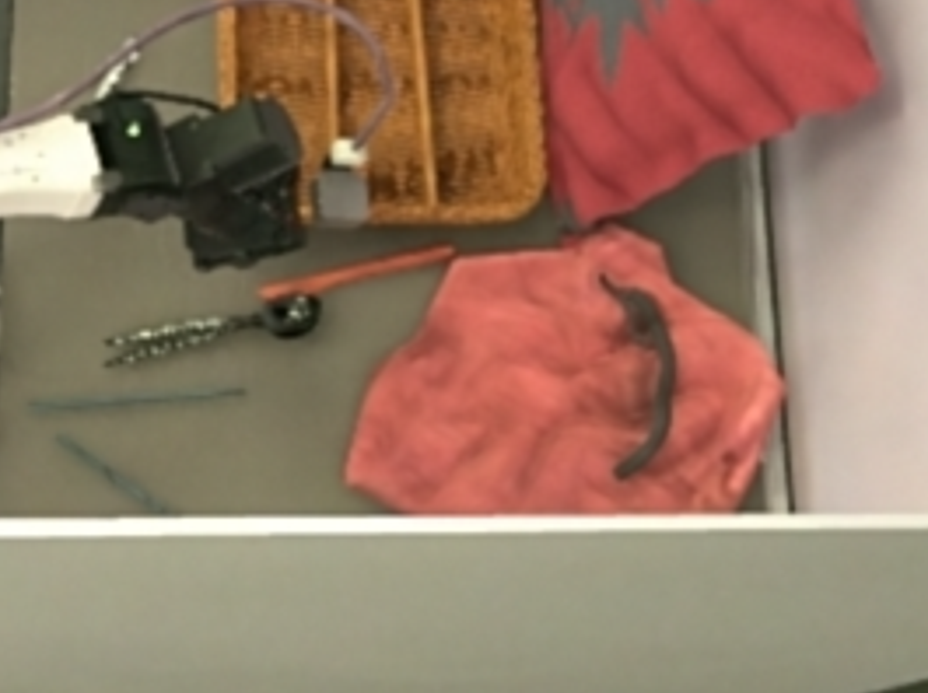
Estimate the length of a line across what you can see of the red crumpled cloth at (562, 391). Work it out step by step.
Real size ≈ 33.6 cm
Edges: (423, 322), (748, 484)
Apparent size = √((748 - 423)² + (484 - 322)²) = 363 px
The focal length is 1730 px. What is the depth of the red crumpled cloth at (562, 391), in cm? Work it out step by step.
Distance = focal length · real size / apparent size = 1730 · 33.6 / 363 = 160.1 cm
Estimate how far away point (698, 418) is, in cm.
157.8
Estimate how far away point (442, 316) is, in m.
1.611
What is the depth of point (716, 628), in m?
0.975
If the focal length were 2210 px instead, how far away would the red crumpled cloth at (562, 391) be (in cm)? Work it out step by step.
Distance = focal length · real size / apparent size = 2210 · 33.6 / 363 = 204.6 cm
